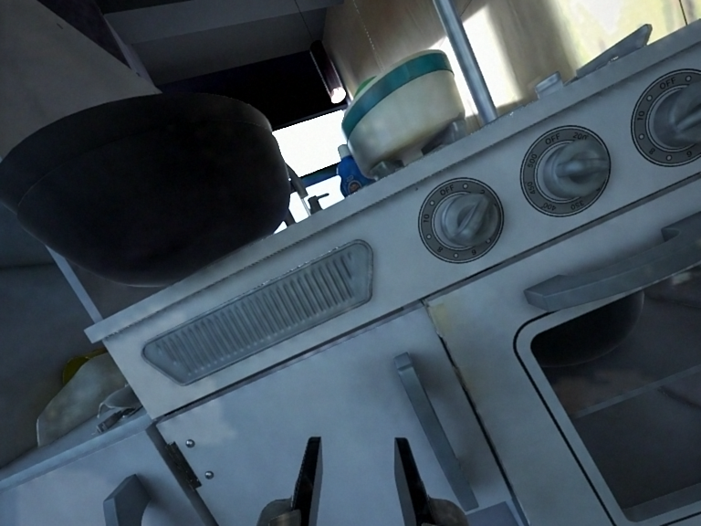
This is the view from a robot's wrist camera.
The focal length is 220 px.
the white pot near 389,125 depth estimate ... 20 cm
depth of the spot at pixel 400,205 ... 16 cm
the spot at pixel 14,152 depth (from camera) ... 10 cm
